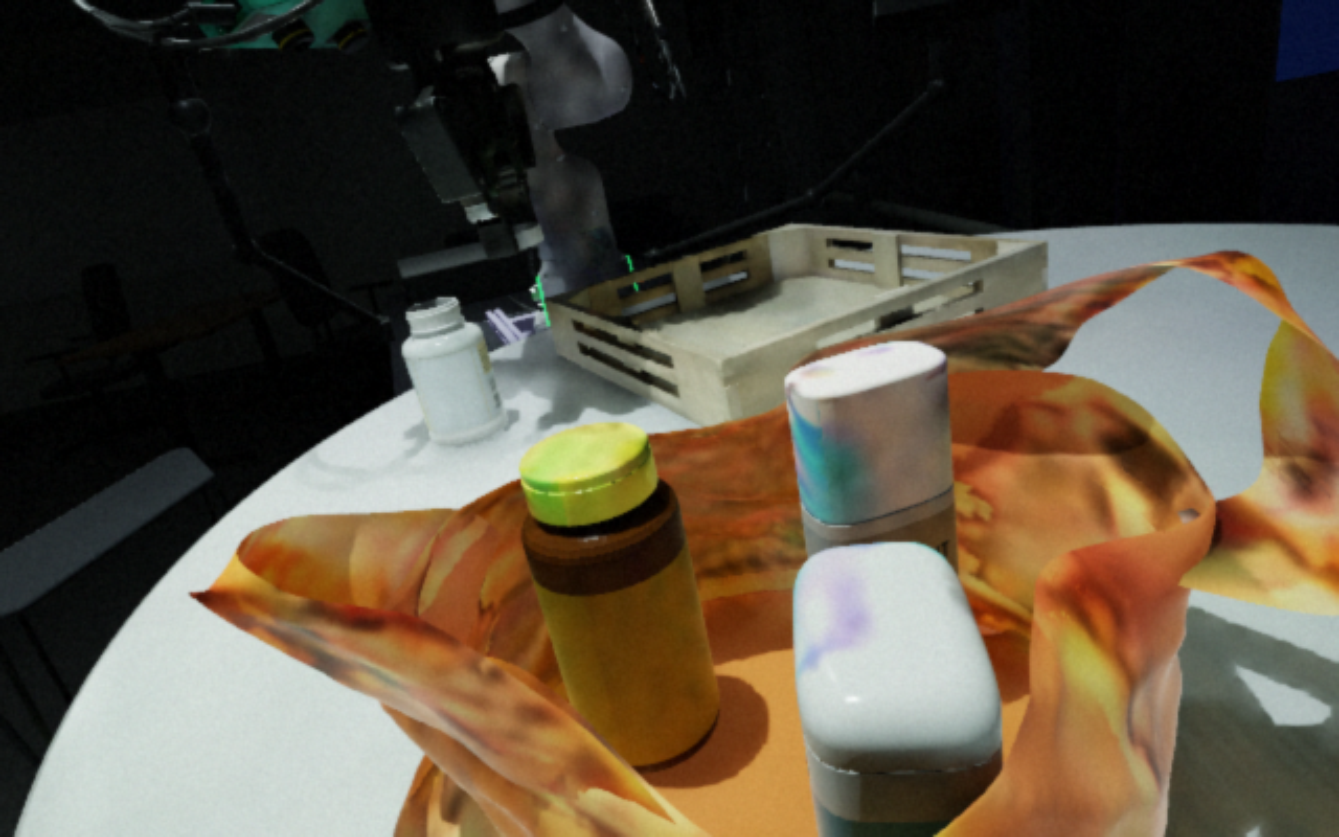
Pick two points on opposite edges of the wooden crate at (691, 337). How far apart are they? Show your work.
Real span ~ 34.0 cm
Edge pixels: (596, 373), (1034, 240)
Span in pixels = sqrt((1034 - 596)**2 + (373 - 240)**2) = 458 px
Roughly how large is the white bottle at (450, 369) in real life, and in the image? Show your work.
Real span ~ 10.5 cm
Edge pixels: (428, 301), (475, 441)
Span in pixels = sqrt((475 - 428)**2 + (441 - 301)**2) = 148 px
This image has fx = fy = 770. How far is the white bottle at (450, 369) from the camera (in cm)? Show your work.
Distance from the camera = focal length * real span / span in pixels = 770 * 10.5 / 148 = 54.6 cm
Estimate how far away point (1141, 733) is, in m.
0.168
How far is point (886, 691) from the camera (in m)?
0.136
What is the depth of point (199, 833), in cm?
26.2
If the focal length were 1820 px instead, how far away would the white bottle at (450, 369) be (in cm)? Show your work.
Distance from the camera = focal length * real span / span in pixels = 1820 * 10.5 / 148 = 129.1 cm
